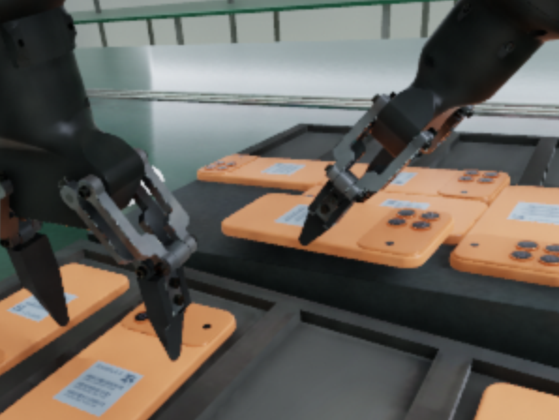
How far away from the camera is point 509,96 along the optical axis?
3.317 ft

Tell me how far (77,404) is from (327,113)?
78.8 centimetres

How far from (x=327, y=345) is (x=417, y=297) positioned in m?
0.07

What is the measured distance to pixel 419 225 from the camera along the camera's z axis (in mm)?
385

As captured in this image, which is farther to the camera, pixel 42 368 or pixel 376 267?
pixel 376 267

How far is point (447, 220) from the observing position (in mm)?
394

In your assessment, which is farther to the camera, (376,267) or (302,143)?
(302,143)

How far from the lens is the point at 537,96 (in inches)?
39.17

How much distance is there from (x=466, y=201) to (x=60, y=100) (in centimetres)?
35.4

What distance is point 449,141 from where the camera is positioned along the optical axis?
71.5 centimetres

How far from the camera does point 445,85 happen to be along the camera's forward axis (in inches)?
12.62

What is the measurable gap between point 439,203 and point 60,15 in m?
0.35

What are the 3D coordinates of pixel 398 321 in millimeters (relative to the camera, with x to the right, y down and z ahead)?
(82, 79, 383)

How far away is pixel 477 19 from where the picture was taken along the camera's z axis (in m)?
0.30

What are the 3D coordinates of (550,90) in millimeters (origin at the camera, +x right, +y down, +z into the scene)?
(457, -193, 1025)

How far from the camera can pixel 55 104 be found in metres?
0.23

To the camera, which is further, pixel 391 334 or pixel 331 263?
pixel 331 263
